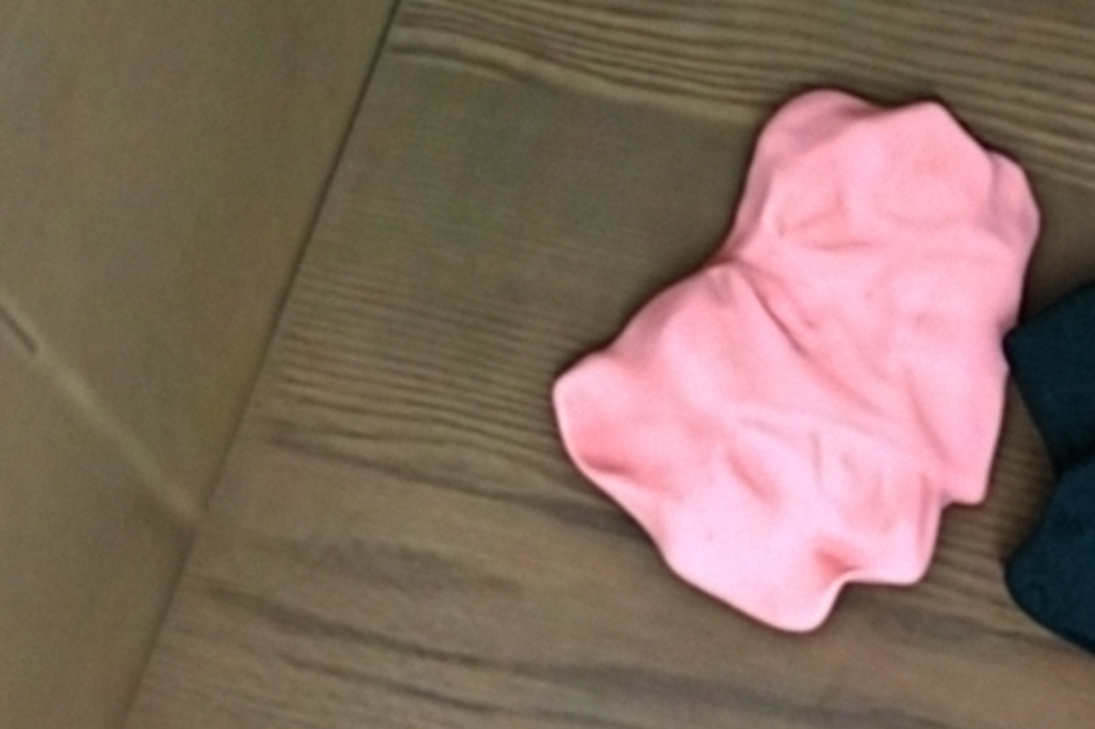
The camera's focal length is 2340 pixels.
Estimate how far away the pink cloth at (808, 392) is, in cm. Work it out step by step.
Physical size ≈ 21.9 cm
Opposite edges: (668, 564), (1002, 156)
Apparent size = √((1002 − 668)² + (564 − 156)²) = 527 px
Distance = focal length × physical size / apparent size = 2340 × 21.9 / 527 = 97.2 cm
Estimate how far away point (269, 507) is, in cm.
97.6
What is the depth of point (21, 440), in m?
0.802
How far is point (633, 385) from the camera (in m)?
0.951
